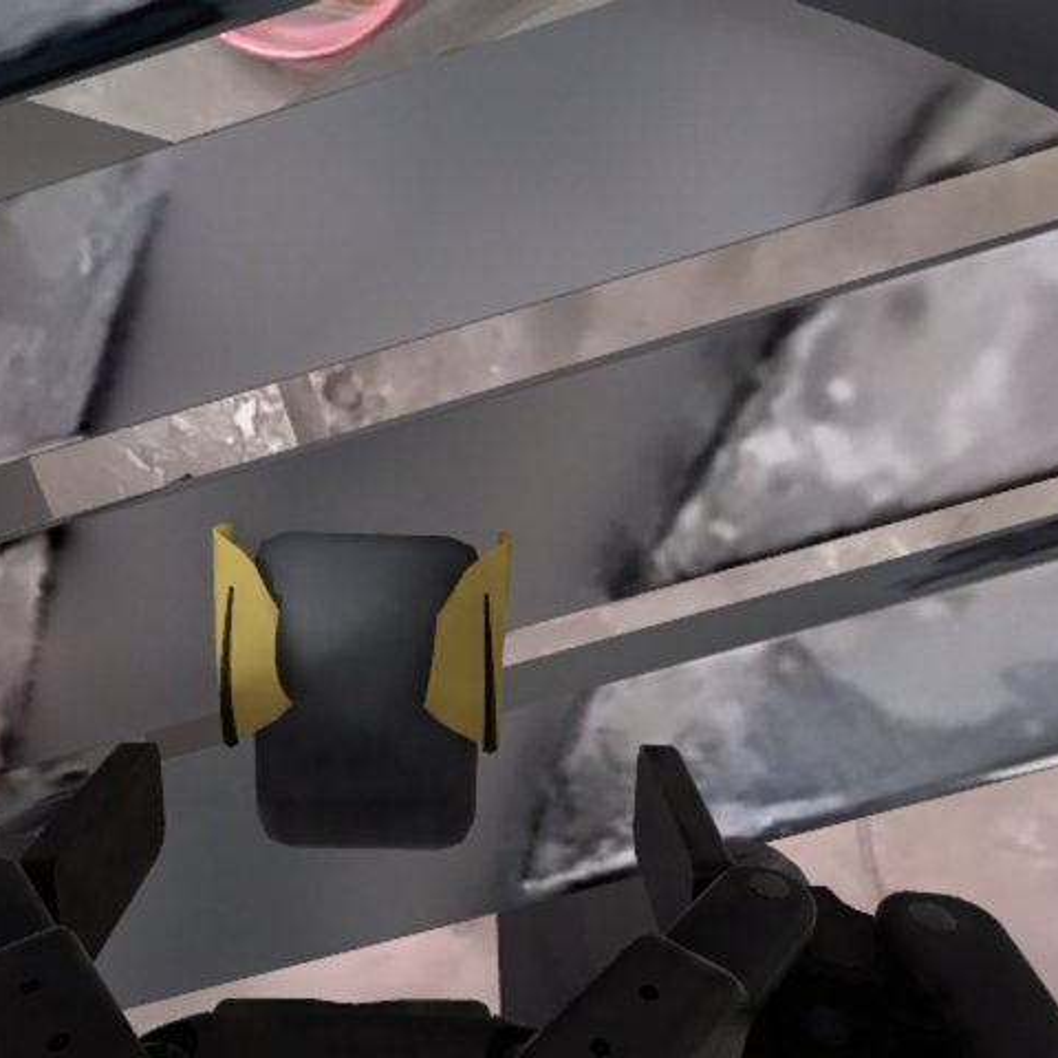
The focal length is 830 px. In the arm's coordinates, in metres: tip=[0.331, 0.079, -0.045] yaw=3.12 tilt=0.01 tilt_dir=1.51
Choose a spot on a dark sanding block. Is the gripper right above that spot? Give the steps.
Dark sanding block: pixel (393, 618)
Going straight down, the gripper lands at: (411, 721)
Gap right in the image ≈ -0.004 m
Gap up in the image ≈ 0.023 m
Image right, in the arm's axes = (cos(yaw), sin(yaw)) = (cos(3.12), sin(3.12)) = (-1.000, 0.022)
Image up, in the arm's axes = (-sin(yaw), cos(yaw)) = (-0.022, -1.000)
Move = gap right × image right + gap up × image up = -0.004 × (-1.000, 0.022) + 0.023 × (-0.022, -1.000) = (0.003, -0.023) m
New position = tip + move = (0.331, 0.079) + (0.003, -0.023) = (0.334, 0.056) m
Length of the move = √(0.003² + (-0.023)²) = 0.023 m
Lined up (within 0.02 m)? 0.023 ≥ 0.02, so no
